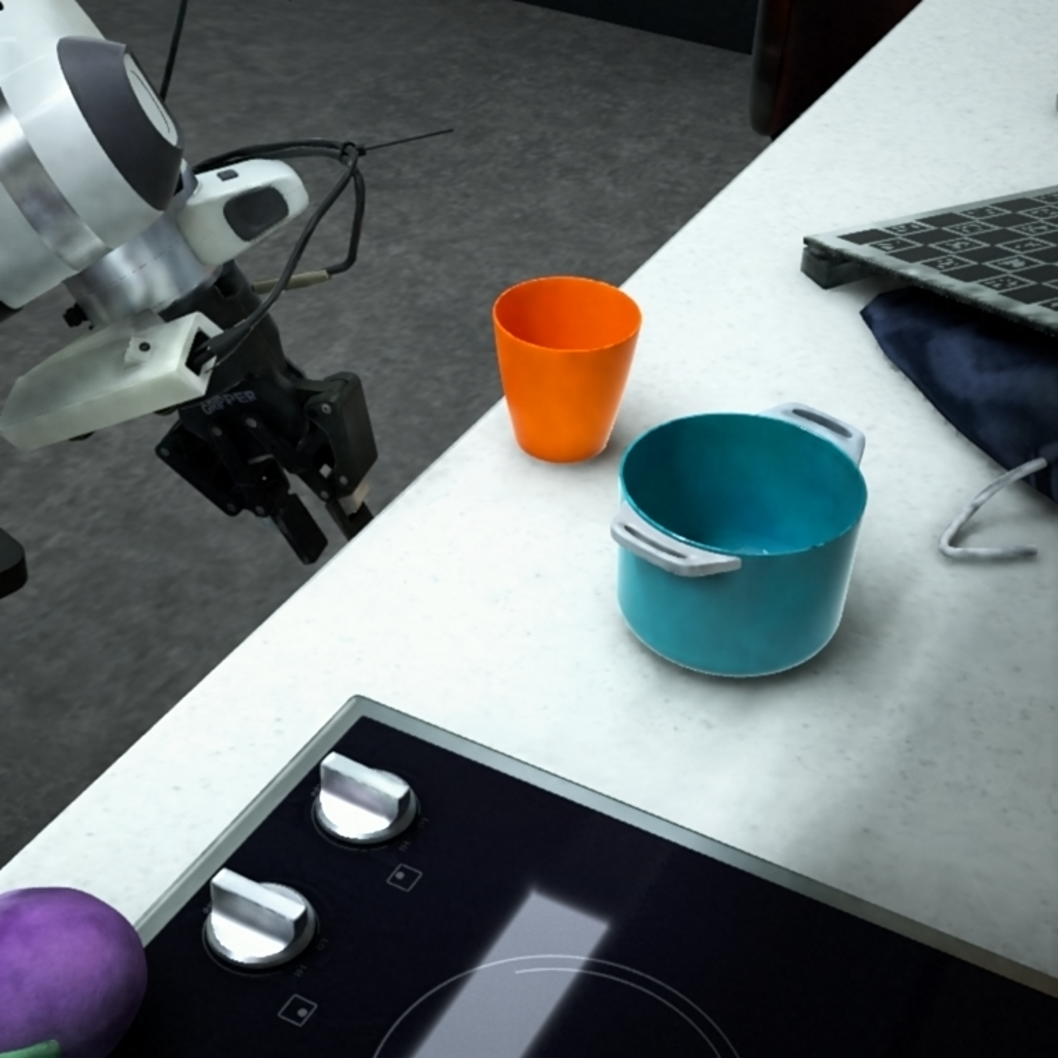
Tell me how far into the scene the teal pot sits, measured from the camera. (in millimetres) Format: JSON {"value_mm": 812}
Hey, how wide's the teal pot? (in millimetres) Format: JSON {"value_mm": 111}
What gripper opening do I need for the orange cup? (in millimetres) Format: JSON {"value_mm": 68}
Quick one: is the hob knob seen at (372,803) under 19 mm wide? Format: JSON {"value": false}
Which of the hob knob seen at (372,803) and the orange cup is at the greater distance from the camera? Format: JSON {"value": "orange cup"}
How much length does the orange cup have? (in millimetres) Format: JSON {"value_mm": 101}
